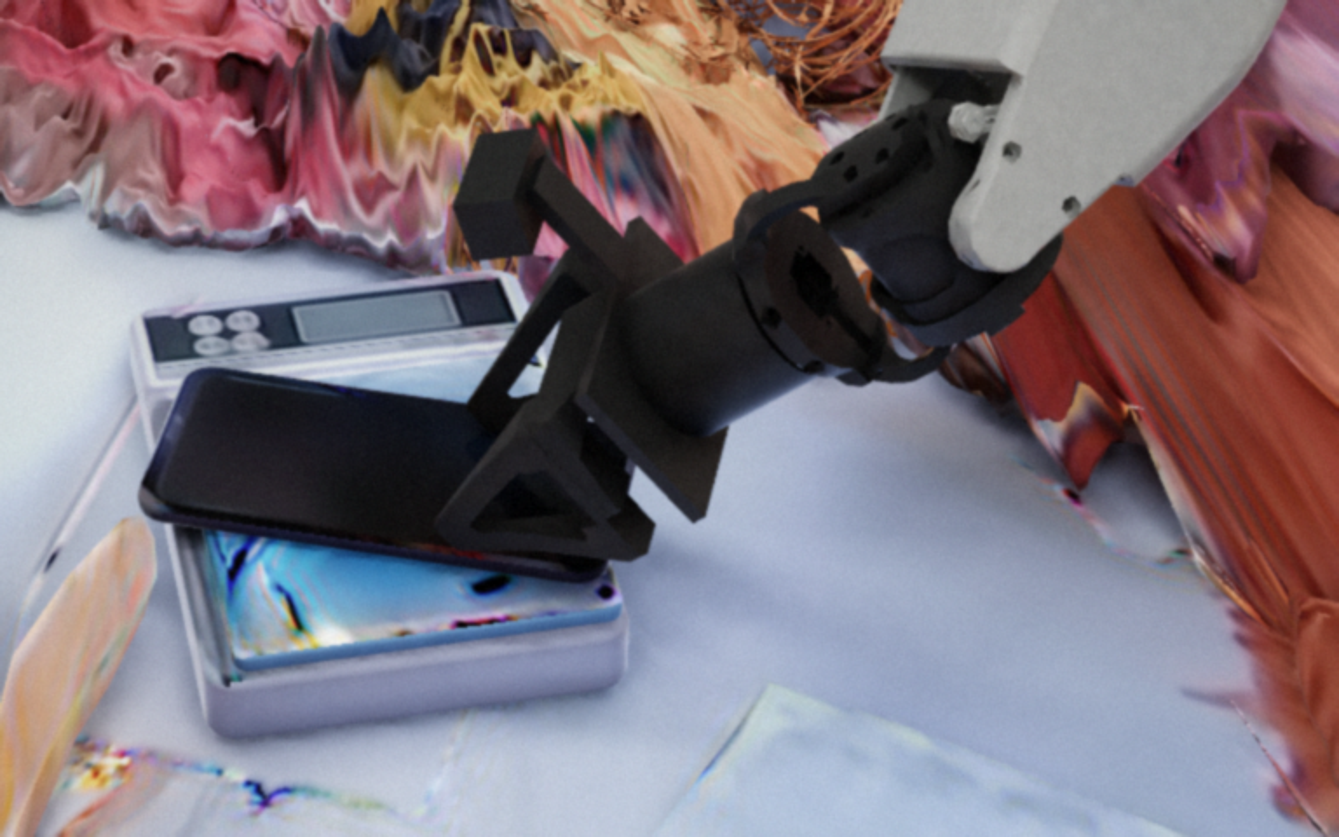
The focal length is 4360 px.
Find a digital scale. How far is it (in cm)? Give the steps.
Pixel: (375, 644)
Edges: (186, 630), (625, 669)
Size in pixels = sqrt((625 - 186)**2 + (669 - 630)**2) = 441 px
True size ~ 15.9 cm
Depth = focal length * true size / size in pixels = 4360 * 15.9 / 441 = 157.2 cm
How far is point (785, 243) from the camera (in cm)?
150.6
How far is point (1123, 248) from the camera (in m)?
1.67
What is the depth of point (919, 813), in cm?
154.3
